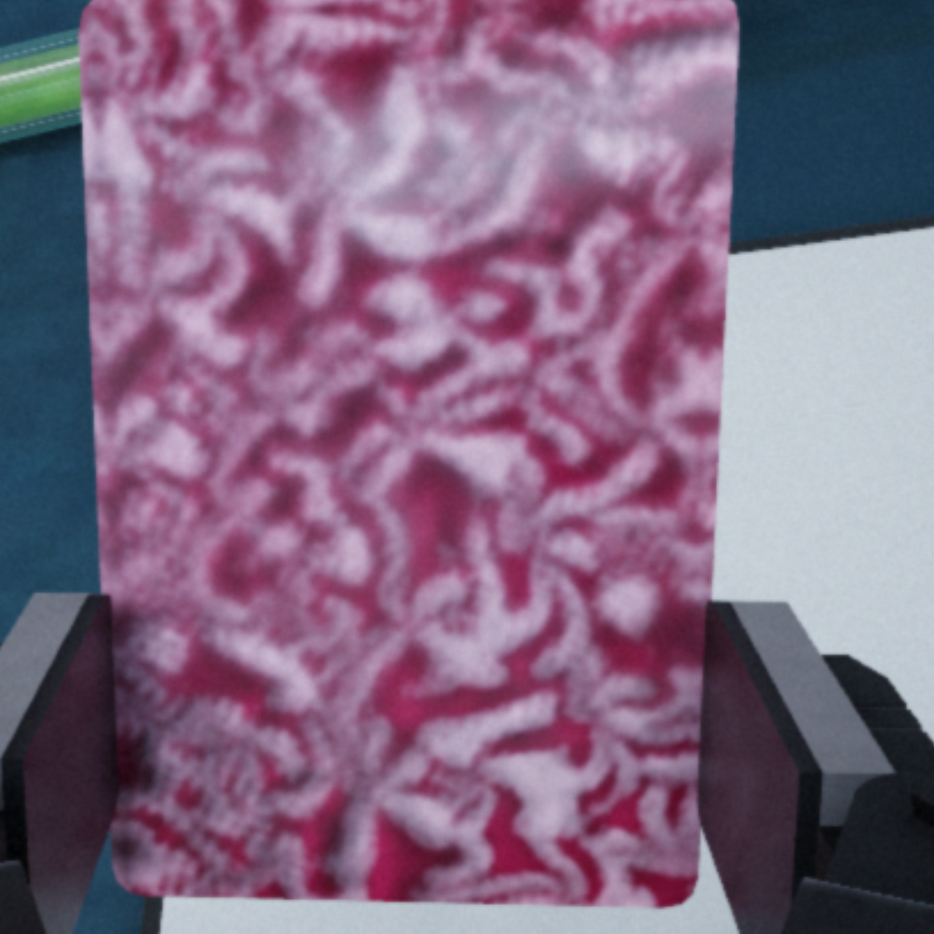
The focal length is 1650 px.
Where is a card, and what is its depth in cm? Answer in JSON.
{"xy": [449, 502], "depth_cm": 14.9}
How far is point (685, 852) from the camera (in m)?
0.15
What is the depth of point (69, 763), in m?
0.13
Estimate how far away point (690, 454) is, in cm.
14.6
